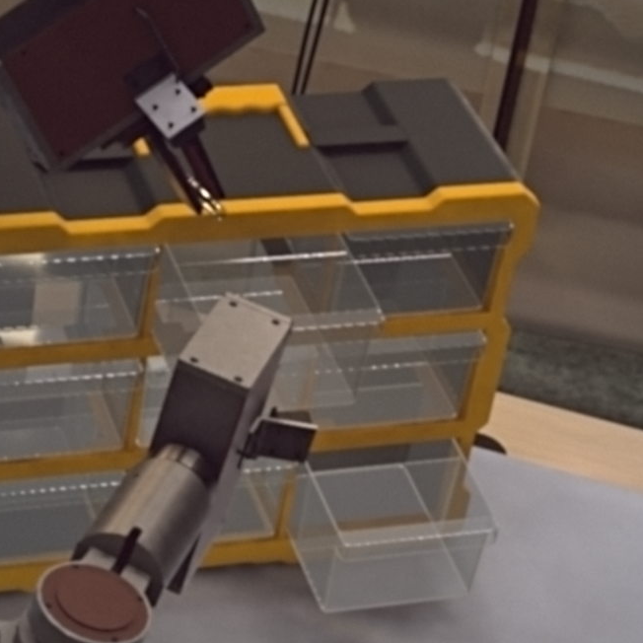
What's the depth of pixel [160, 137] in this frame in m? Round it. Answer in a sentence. The camera sees pixel [160, 137] at a depth of 1.6 m.
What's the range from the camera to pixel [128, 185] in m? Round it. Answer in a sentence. Pixel [128, 185] has a depth from the camera of 1.7 m.
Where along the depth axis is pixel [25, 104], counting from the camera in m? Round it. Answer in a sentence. The camera is separated from pixel [25, 104] by 1.5 m.
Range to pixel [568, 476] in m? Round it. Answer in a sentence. Seen from the camera, pixel [568, 476] lies at a depth of 2.1 m.
